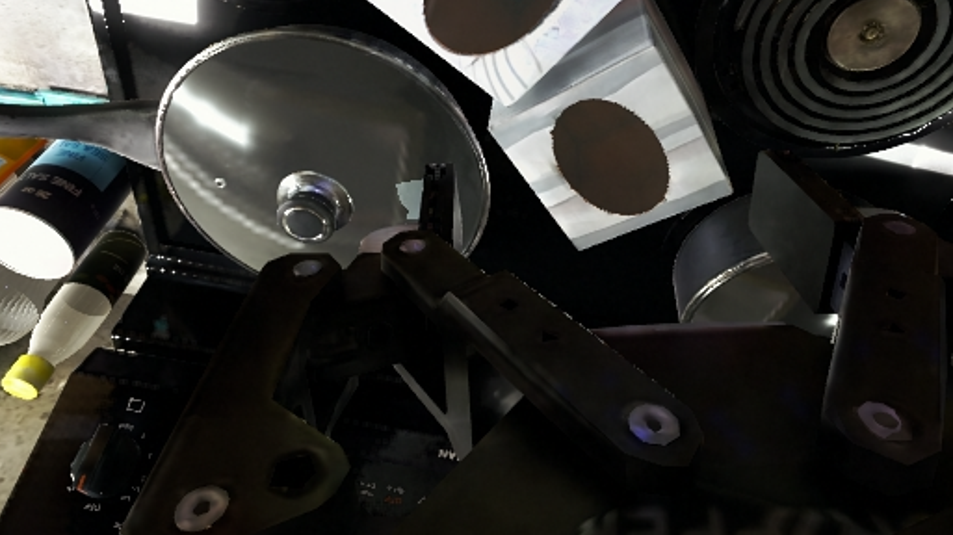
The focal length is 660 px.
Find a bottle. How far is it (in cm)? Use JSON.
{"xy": [119, 257], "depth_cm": 73.8}
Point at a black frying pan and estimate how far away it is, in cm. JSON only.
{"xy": [103, 125], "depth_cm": 51.0}
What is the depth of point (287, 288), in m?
0.11
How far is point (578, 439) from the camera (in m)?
0.08
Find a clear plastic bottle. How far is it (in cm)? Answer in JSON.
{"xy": [17, 309], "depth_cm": 60.5}
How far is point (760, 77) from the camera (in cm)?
51.3
